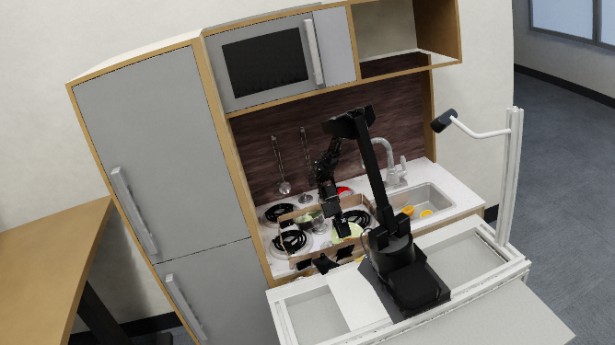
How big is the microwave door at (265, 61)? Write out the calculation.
True size ≈ 25.1 cm
Edges: (213, 75), (318, 47)
Apparent size = √((318 − 213)² + (75 − 47)²) = 109 px
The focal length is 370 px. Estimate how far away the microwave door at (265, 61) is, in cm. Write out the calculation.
Depth = focal length × true size ÷ apparent size = 370 × 25.1 ÷ 109 = 85.2 cm
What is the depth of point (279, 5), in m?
1.069
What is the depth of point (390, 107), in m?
1.223
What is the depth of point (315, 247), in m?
1.022
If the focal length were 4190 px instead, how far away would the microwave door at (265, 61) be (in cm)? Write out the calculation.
Depth = focal length × true size ÷ apparent size = 4190 × 25.1 ÷ 109 = 964.9 cm
